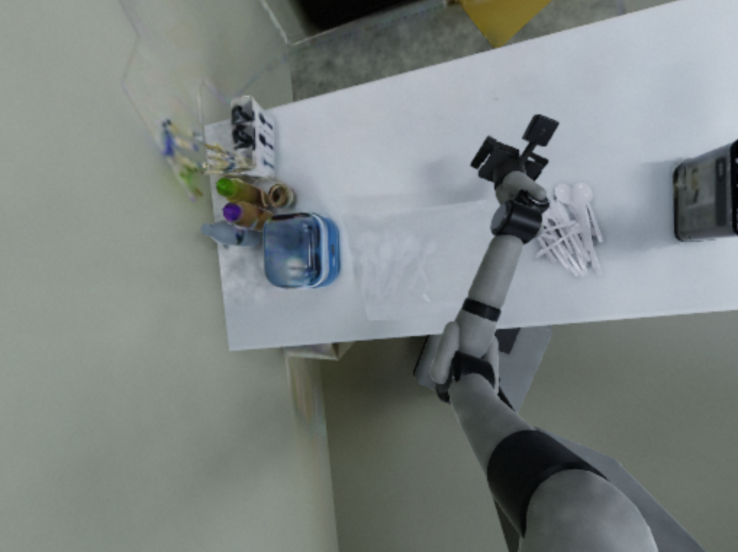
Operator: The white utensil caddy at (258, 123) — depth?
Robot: 76.9 cm
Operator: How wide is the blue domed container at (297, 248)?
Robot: 15.4 cm
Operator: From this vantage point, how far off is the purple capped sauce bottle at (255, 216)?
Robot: 76.0 cm
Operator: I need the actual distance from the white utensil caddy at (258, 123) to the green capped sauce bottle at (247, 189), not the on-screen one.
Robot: 17.9 cm
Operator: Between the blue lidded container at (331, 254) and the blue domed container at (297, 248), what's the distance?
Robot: 10.6 cm
